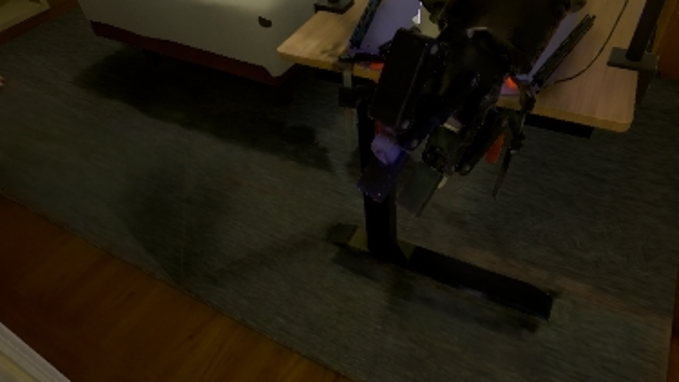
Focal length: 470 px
Next: point (473, 292) or point (542, 105), which is closer to the camera? Answer: point (542, 105)
Next: point (571, 239) or point (214, 169), which is closer to the camera? Answer: point (571, 239)
At what distance from the camera does point (645, 230) appear in cm? A rough figure will do. Just the number. Answer: 148
What is the distance between point (214, 169) and point (542, 105), measured point to point in cm? A rough figure will do. Just the number. Answer: 136
What's the z-distance of point (229, 294) from the camera in cm? A rough figure will do. Just the number. Answer: 146
Is point (489, 290) more than 60 centimetres from where the picture was taken? Answer: Yep
